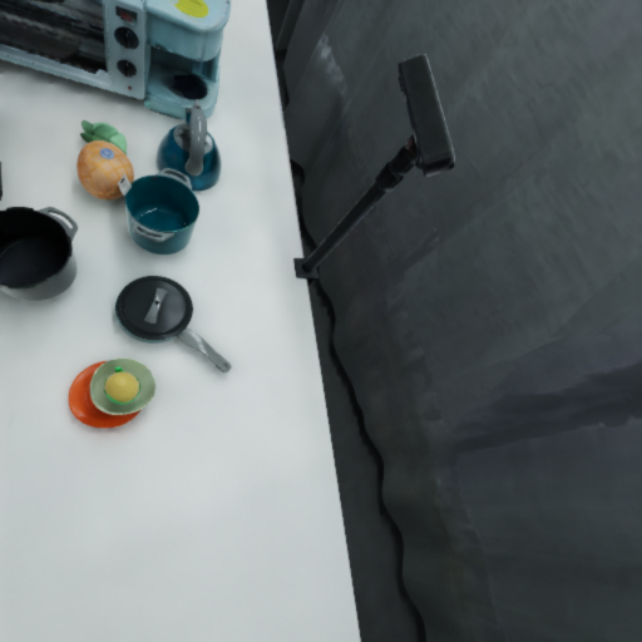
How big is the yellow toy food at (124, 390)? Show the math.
Real span ≈ 5.0 cm
Opposite edges: (109, 376), (135, 399)
Span in pixels = √((135 - 109)² + (399 - 376)²) = 35 px
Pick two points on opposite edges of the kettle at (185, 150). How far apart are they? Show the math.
Real span ≈ 12.1 cm
Opposite edges: (155, 163), (214, 139)
Span in pixels = √((214 - 155)² + (163 - 139)²) = 64 px
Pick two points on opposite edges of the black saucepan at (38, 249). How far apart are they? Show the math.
Real span ≈ 12.9 cm
Opposite edges: (38, 209), (38, 300)
Span in pixels = 300 - 209 = 91 px
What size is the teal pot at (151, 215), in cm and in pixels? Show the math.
Real span ≈ 14.4 cm
Opposite edges: (162, 169), (162, 254)
Span in pixels = 254 - 169 = 85 px
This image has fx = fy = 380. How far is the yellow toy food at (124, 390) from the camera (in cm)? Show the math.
Distance from the camera = focal length × real span / span in pixels = 380 × 5.0 / 35 = 54.3 cm
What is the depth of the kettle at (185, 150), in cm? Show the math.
Distance from the camera = focal length × real span / span in pixels = 380 × 12.1 / 64 = 71.8 cm
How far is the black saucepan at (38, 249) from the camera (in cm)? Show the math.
Distance from the camera = focal length × real span / span in pixels = 380 × 12.9 / 91 = 53.9 cm
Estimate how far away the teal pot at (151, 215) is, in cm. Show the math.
Distance from the camera = focal length × real span / span in pixels = 380 × 14.4 / 85 = 64.4 cm
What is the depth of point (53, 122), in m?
0.699
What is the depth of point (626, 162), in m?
0.670
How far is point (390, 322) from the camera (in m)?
1.259
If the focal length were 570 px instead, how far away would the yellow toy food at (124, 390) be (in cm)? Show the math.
Distance from the camera = focal length × real span / span in pixels = 570 × 5.0 / 35 = 81.4 cm
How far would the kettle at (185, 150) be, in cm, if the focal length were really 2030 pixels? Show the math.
Distance from the camera = focal length × real span / span in pixels = 2030 × 12.1 / 64 = 383.8 cm
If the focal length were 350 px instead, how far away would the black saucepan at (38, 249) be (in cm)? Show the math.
Distance from the camera = focal length × real span / span in pixels = 350 × 12.9 / 91 = 49.6 cm
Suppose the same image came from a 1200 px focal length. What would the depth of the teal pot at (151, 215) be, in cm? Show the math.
Distance from the camera = focal length × real span / span in pixels = 1200 × 14.4 / 85 = 203.3 cm
